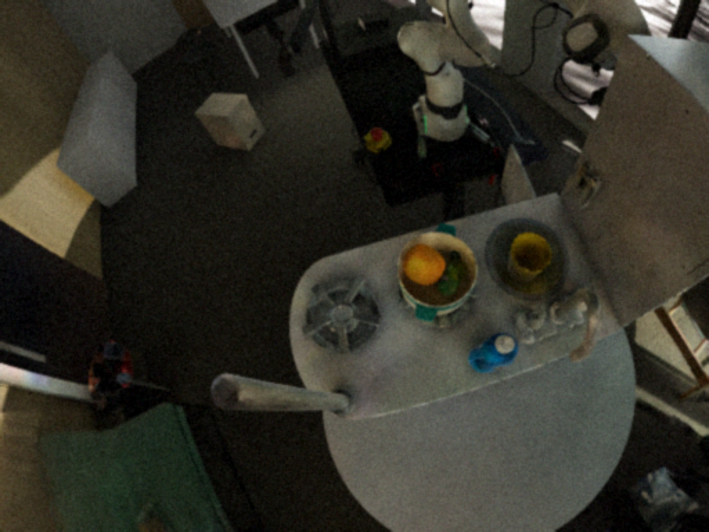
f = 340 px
Straight-line distance, the yellow cup near (524, 252) to the stop button near (377, 142): 650 mm.
The distance between the lens and the yellow cup near (524, 252) is 610 mm.
Between the spot at pixel (697, 250) and the spot at pixel (331, 283), the distance is 575 mm.
The depth of the stop button near (377, 142) is 1071 mm.
The spot at pixel (697, 250) lies at roughly 267 mm from the camera.
Seen from the camera, the spot at pixel (461, 187) lies at a depth of 1247 mm.
Of the spot at pixel (348, 92) and the spot at pixel (687, 148), the lower depth value goes to the spot at pixel (687, 148).
Of the spot at pixel (273, 27) and the spot at pixel (447, 166), the more remote from the camera is the spot at pixel (447, 166).
